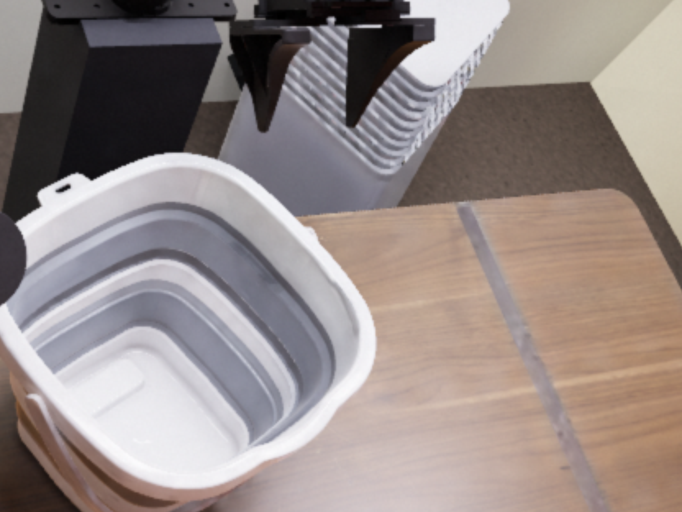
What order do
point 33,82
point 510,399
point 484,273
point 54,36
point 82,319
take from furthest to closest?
1. point 33,82
2. point 54,36
3. point 484,273
4. point 510,399
5. point 82,319

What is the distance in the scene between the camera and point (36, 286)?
35.22 inches

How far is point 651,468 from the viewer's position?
117.0cm

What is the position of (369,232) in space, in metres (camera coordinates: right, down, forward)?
(0.028, -0.023, 1.221)

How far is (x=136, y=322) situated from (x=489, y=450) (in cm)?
33.5

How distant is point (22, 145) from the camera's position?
152.5 cm

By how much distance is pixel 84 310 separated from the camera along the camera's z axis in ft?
3.191

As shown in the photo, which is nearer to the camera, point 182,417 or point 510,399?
point 182,417

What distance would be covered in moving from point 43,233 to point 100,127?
0.504 metres

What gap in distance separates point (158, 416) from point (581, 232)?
52.0cm

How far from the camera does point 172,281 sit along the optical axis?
101.0 cm

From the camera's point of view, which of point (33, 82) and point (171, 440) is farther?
point (33, 82)

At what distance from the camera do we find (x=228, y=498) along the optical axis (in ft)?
3.318

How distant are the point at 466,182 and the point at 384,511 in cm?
155.5

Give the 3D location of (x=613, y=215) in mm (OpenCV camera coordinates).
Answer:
(296, -44, 1350)

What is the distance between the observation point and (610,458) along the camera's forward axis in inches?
45.68

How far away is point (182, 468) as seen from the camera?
1010mm
